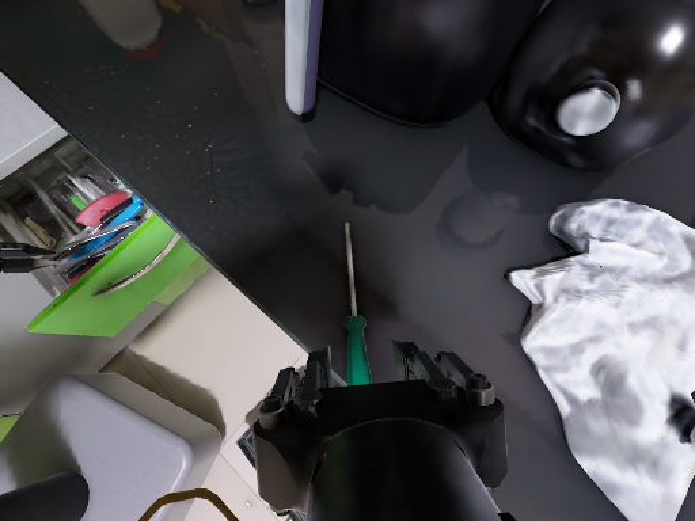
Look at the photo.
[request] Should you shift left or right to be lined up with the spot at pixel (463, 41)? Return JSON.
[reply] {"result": "right"}
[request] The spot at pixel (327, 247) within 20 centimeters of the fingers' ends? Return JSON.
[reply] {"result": true}
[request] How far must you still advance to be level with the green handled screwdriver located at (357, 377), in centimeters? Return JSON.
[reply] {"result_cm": 2.0}
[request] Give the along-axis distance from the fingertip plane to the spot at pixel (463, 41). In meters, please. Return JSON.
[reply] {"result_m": 0.031}
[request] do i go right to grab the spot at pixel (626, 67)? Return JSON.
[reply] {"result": true}
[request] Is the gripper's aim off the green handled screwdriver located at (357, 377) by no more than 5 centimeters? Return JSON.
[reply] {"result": true}
